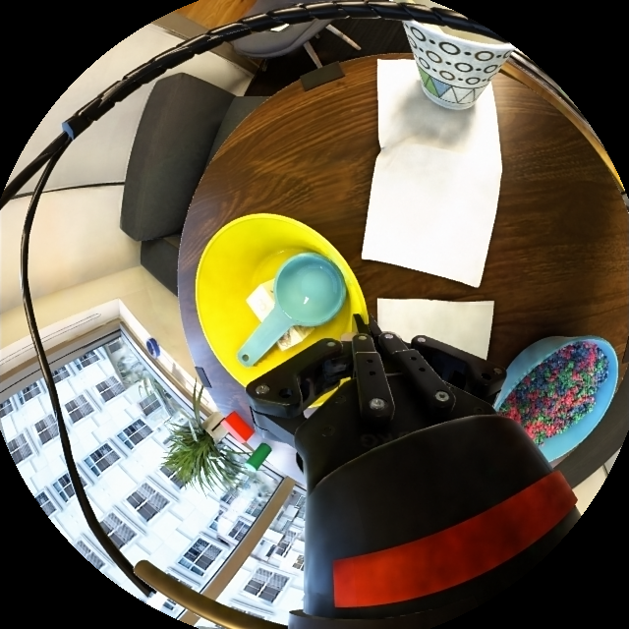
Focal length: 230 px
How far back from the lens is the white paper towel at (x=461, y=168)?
about 14.4 centimeters
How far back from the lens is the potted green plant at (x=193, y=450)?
about 63.6 centimeters
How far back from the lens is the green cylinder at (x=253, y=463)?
about 37.0 centimeters
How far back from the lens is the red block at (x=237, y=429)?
about 39.5 centimeters
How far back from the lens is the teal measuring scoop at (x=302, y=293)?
about 22.3 centimeters
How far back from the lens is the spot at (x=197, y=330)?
about 37.6 centimeters
